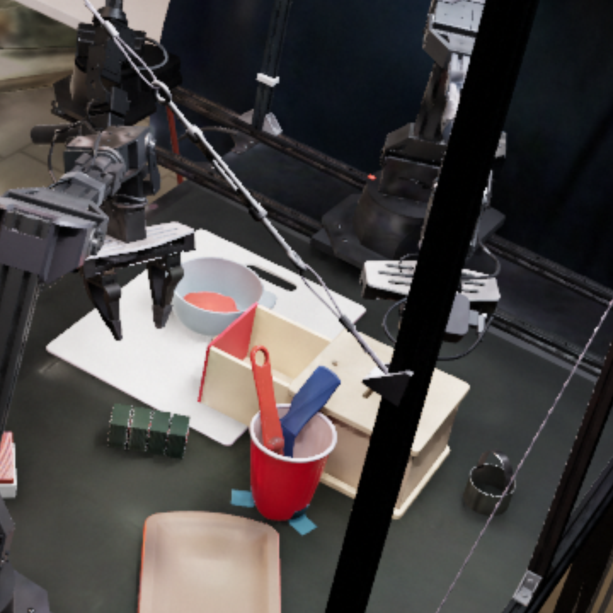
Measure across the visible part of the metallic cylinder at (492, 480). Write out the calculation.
Physical size ≈ 8.0 cm
Opposite edges: (480, 513), (503, 451)
Size in the image = √((503 - 480)² + (513 - 451)²) = 66 px
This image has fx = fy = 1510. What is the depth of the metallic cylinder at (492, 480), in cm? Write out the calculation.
Depth = focal length × physical size / size in the image = 1510 × 8.0 / 66 = 183.0 cm
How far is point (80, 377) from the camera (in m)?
1.84
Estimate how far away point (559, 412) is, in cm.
194.7
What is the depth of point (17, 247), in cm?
133.7
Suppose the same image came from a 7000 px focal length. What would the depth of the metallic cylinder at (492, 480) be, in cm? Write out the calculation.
Depth = focal length × physical size / size in the image = 7000 × 8.0 / 66 = 848.5 cm
